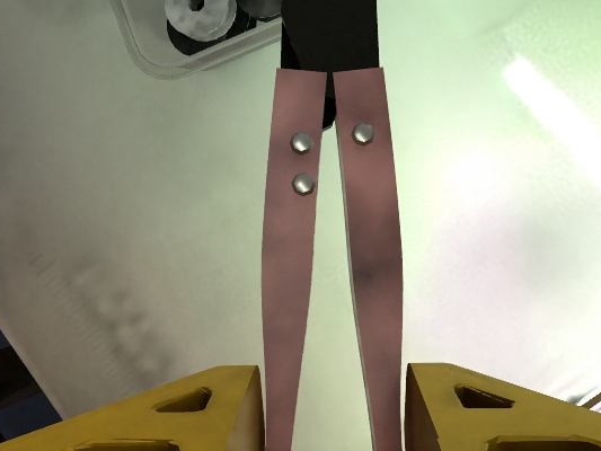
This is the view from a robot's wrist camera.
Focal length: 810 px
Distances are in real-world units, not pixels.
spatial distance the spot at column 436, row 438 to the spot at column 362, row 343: 2.2 cm.
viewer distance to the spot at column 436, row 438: 7.5 cm.
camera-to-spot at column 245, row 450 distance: 8.6 cm.
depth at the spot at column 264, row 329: 9.6 cm.
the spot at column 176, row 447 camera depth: 7.5 cm.
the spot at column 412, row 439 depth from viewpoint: 9.4 cm.
